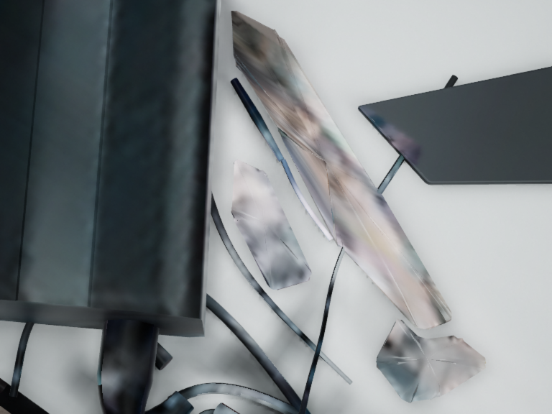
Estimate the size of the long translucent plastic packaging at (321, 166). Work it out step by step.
Physical span ≈ 18.1 cm
Edge pixels: (232, 24), (423, 329)
Span in the image = √((423 - 232)² + (329 - 24)²) = 360 px
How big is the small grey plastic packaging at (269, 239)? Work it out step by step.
Physical span ≈ 6.8 cm
Edge pixels: (234, 162), (291, 286)
Span in the image = √((291 - 234)² + (286 - 162)²) = 136 px
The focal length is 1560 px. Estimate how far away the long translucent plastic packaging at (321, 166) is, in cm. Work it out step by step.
Depth = focal length × physical span / span in the image = 1560 × 18.1 / 360 = 78.4 cm
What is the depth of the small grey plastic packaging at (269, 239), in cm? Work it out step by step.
Depth = focal length × physical span / span in the image = 1560 × 6.8 / 136 = 78.0 cm
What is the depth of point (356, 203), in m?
0.762
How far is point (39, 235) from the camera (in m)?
0.708
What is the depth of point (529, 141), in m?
0.772
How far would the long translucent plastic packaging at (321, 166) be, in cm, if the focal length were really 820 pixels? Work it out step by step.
Depth = focal length × physical span / span in the image = 820 × 18.1 / 360 = 41.2 cm
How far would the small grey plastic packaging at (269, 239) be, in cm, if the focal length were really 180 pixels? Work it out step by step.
Depth = focal length × physical span / span in the image = 180 × 6.8 / 136 = 9.0 cm
